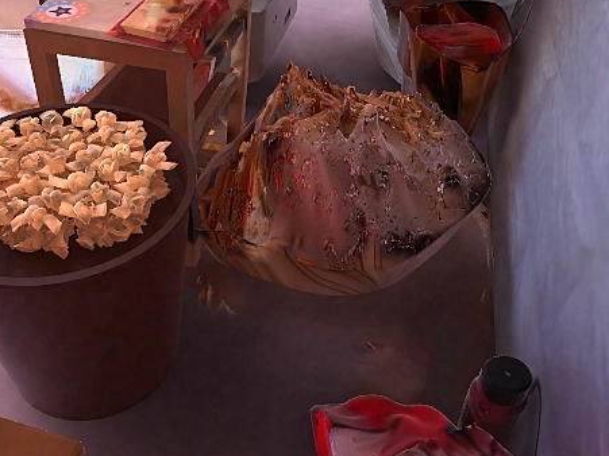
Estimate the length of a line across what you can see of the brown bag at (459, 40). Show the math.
Actual size ≈ 25.7 cm
Edge pixels: (399, 14), (506, 62)
Size in the image = √((506 − 399)² + (62 − 14)²) = 117 px
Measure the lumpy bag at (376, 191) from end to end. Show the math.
Actual size ≈ 49.1 cm
Edge pixels: (268, 280), (459, 124)
Size in the image = √((459 − 268)² + (280 − 124)²) = 247 px
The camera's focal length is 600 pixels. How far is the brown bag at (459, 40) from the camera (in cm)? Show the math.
Distance = focal length × actual size / size in the image = 600 × 25.7 / 117 = 131.8 cm
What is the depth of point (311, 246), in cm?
100.7
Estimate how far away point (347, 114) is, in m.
1.07
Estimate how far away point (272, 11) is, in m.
1.51
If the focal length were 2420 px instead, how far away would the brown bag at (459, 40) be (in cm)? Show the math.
Distance = focal length × actual size / size in the image = 2420 × 25.7 / 117 = 531.6 cm
